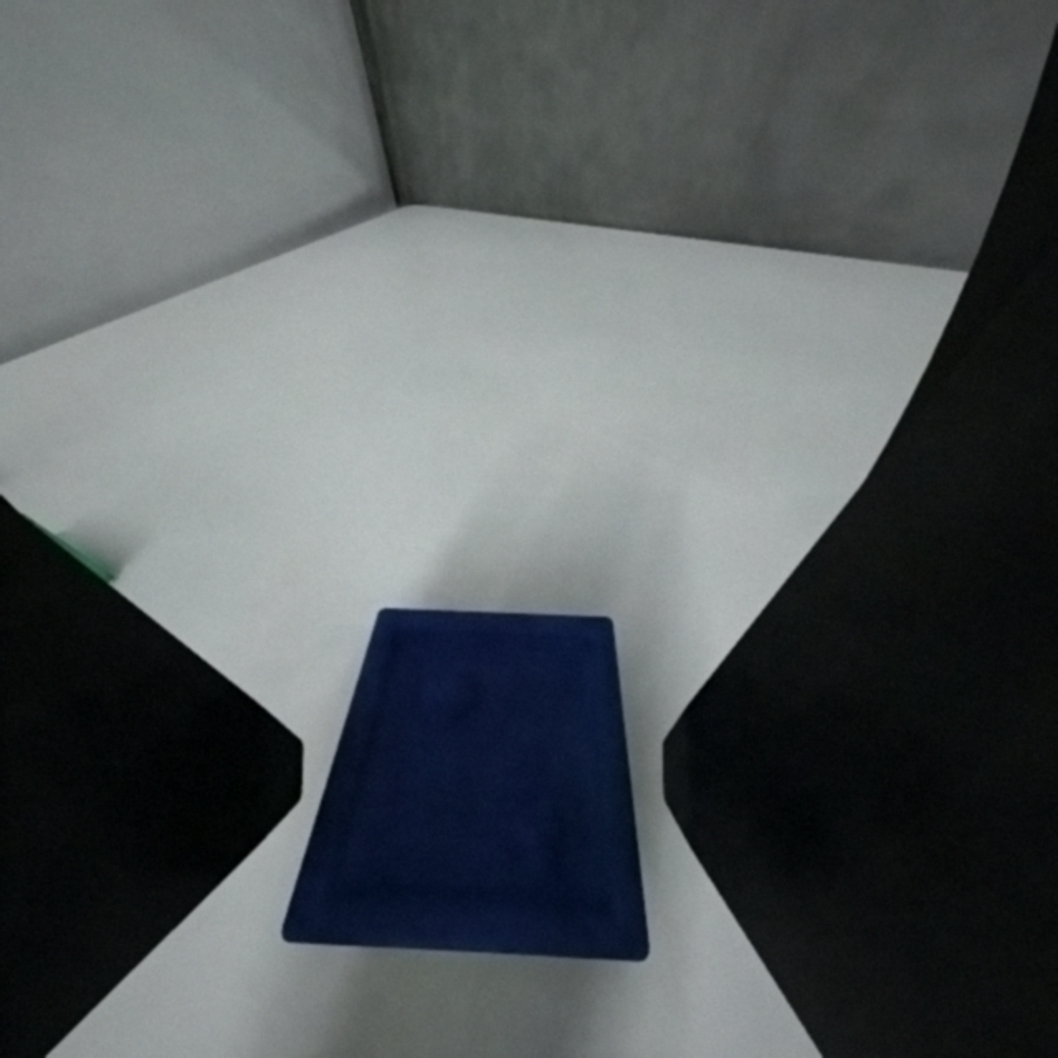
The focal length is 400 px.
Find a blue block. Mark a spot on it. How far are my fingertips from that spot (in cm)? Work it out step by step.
Where the fingertips would meet: pixel (483, 767), depth: about 8.3 cm
Blue block: pixel (533, 820), depth: about 6.6 cm
Forward = object depth - fingertip depth = 6.6 - 8.3 = -1.7 cm
Right of the fingertips: about 1.0 cm
Down from the fingertips: about -0.1 cm
Straight-line distance = sqrt(forward^2 + right^2 + down^2) = sqrt((-1.7)^2 + 1.0^2 + (-0.1)^2) = 2.0 cm
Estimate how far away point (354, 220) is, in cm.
66.8
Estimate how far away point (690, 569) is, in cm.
22.8
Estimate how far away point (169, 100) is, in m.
0.42
